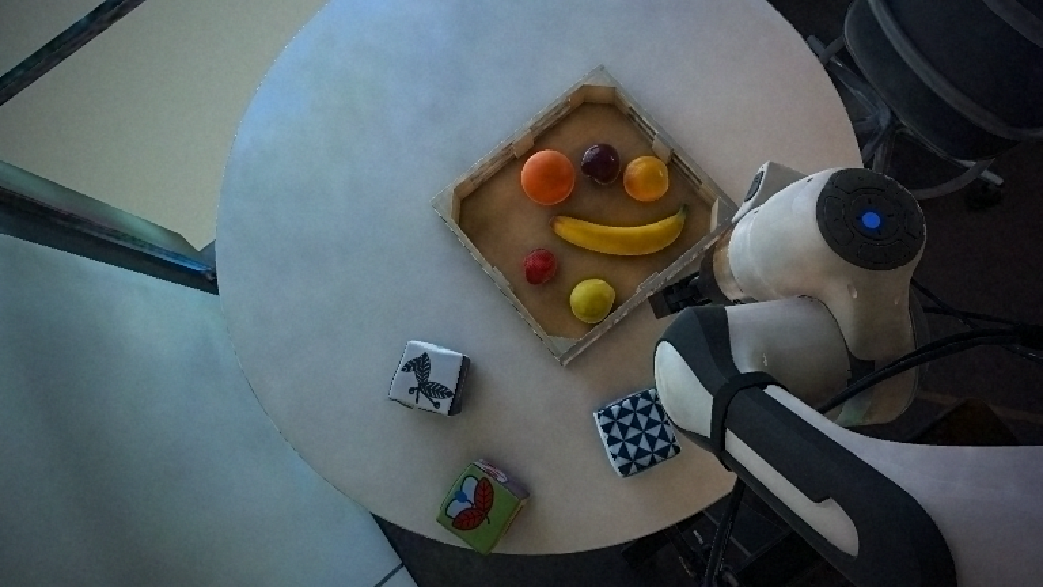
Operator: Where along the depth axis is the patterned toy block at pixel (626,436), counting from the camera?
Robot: 29 in or so.
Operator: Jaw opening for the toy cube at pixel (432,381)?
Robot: The toy cube at pixel (432,381): about 3 in.
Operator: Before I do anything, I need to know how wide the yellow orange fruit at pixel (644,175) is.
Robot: I'd say 2 in.
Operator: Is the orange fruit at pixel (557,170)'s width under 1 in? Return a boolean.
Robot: false
